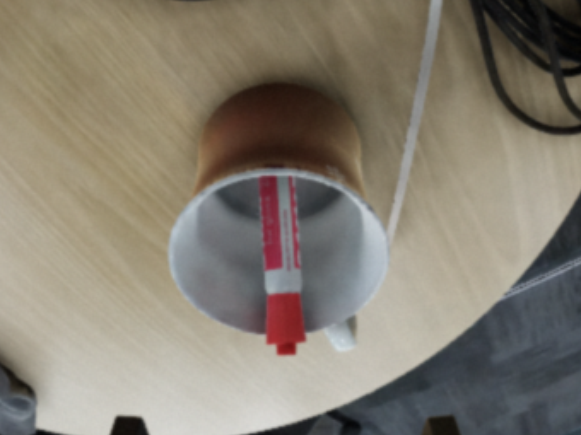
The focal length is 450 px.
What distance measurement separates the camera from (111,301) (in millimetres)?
331

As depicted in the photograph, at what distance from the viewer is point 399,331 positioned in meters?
0.359

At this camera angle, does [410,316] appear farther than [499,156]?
Yes

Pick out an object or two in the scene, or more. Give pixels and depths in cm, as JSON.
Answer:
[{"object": "marker", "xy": [272, 214], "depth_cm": 20.7}]

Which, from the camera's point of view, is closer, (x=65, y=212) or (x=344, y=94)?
(x=344, y=94)

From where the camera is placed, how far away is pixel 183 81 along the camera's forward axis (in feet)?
0.749

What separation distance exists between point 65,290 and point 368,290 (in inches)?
9.81

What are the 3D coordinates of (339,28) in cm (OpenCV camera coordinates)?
(2.5, -9.6, 21.3)

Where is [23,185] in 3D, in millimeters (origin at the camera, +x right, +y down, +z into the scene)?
(-177, -24, 263)

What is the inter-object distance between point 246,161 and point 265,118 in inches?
1.46

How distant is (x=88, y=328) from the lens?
353 millimetres

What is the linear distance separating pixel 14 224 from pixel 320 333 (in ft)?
0.827

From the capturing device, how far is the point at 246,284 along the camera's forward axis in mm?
224

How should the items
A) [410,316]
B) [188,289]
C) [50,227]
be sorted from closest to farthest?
[188,289], [50,227], [410,316]

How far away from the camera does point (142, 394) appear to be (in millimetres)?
419

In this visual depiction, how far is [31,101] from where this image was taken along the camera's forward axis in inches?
9.00

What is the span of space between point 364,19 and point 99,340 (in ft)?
1.080

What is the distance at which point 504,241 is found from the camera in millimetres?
301
